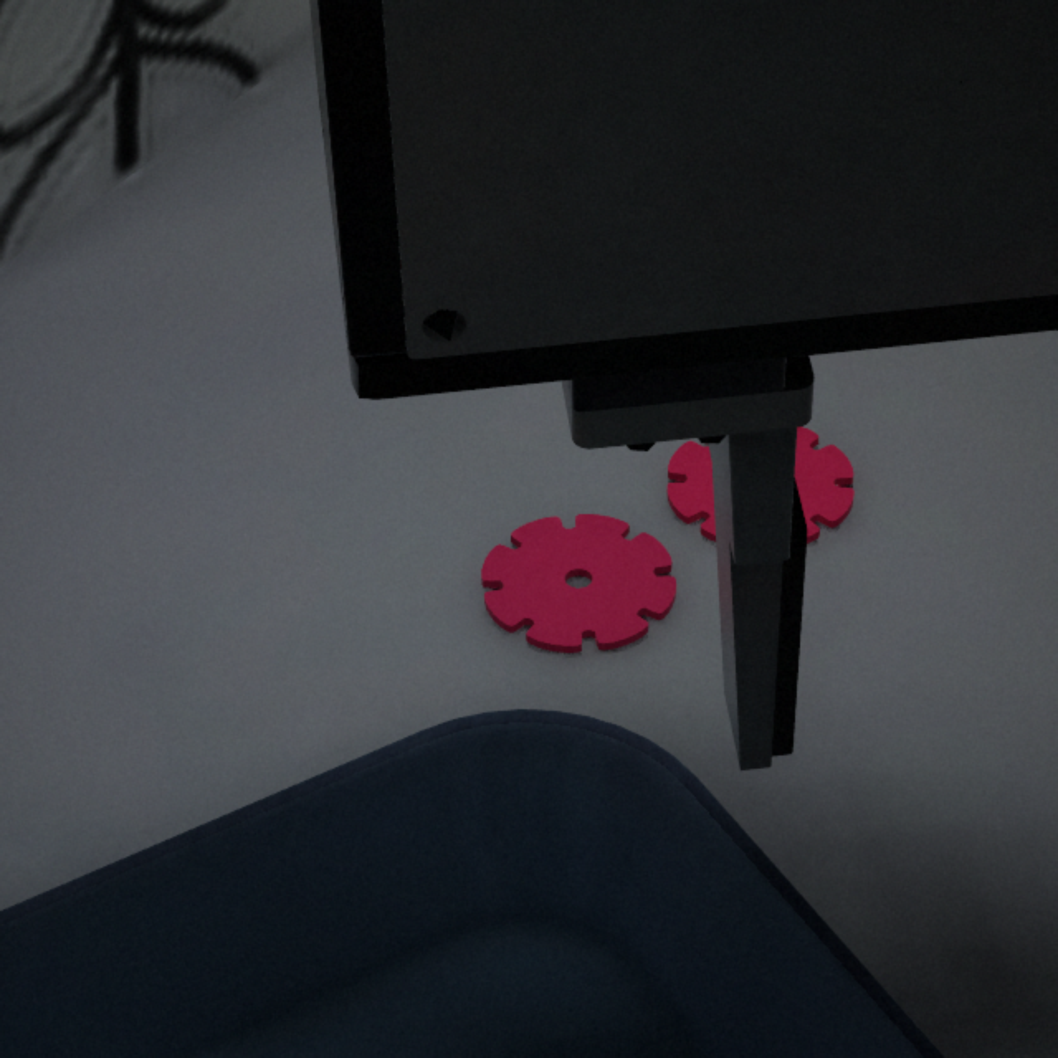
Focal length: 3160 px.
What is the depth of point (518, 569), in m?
0.542
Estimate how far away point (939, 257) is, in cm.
32.9
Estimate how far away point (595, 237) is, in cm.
32.1
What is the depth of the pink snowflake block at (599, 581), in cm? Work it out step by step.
Actual size ≈ 3.0 cm
Edges: (501, 588), (674, 577)
Apparent size = √((674 - 501)² + (588 - 577)²) = 173 px
Distance = focal length × actual size / apparent size = 3160 × 3.0 / 173 = 54.8 cm
